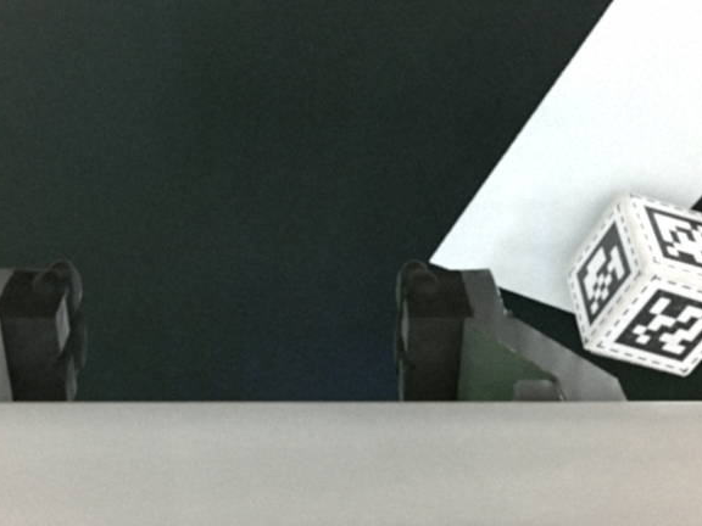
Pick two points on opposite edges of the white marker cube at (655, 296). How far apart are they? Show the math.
Physical span ~ 4.1 cm
Edge pixels: (635, 363), (682, 208)
Span in pixels = sqrt((682 - 635)**2 + (363 - 208)**2) = 162 px
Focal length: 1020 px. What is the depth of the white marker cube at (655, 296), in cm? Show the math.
Distance = focal length * physical span / span in pixels = 1020 * 4.1 / 162 = 25.8 cm
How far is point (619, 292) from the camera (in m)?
0.241
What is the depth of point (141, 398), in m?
0.315
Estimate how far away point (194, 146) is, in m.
0.251
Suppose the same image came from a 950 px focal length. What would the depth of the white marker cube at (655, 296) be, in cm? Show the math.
Distance = focal length * physical span / span in pixels = 950 * 4.1 / 162 = 24.0 cm
